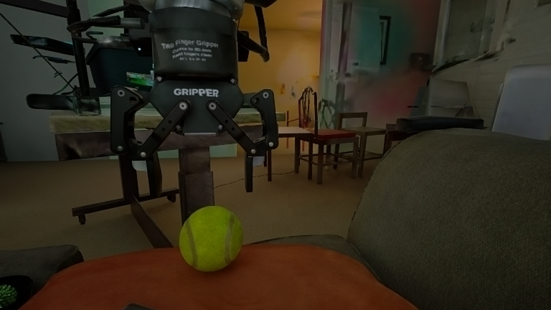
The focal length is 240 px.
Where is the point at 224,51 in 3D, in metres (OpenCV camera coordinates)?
(-0.043, -0.087, 0.205)

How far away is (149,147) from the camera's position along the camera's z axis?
0.723 feet

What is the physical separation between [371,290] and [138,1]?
1.091 ft

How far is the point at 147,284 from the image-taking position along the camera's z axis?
0.717 feet

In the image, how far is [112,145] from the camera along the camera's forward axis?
213 mm

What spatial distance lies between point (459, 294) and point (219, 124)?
1.146 ft

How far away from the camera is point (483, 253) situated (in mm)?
285

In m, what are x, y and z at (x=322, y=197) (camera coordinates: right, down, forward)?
(0.368, 0.335, 1.918)

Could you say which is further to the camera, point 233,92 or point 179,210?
point 179,210

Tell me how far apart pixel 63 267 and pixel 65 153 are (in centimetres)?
21.6

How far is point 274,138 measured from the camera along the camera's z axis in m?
0.244

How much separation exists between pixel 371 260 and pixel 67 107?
71.0 centimetres

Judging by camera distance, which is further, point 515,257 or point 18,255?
point 18,255

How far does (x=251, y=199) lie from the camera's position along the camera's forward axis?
188.1 centimetres

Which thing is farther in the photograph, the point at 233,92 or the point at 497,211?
the point at 497,211

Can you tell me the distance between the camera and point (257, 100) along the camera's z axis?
0.241 metres

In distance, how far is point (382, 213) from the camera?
0.472 metres
